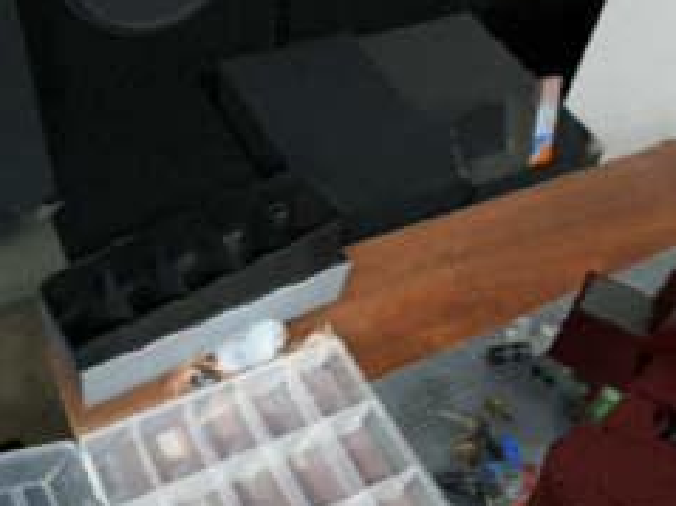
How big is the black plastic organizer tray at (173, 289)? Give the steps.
True size ≈ 28.2 cm
Edge pixels: (51, 347), (344, 218)
Apparent size = sqrt((344 - 51)^2 + (347 - 218)^2) = 320 px
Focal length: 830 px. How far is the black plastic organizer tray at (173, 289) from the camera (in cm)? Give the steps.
Depth = focal length * true size / apparent size = 830 * 28.2 / 320 = 73.1 cm
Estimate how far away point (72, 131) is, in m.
1.042
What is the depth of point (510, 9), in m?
1.744
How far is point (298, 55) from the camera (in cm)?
115.8
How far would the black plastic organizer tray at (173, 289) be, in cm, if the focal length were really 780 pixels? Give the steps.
Depth = focal length * true size / apparent size = 780 * 28.2 / 320 = 68.7 cm
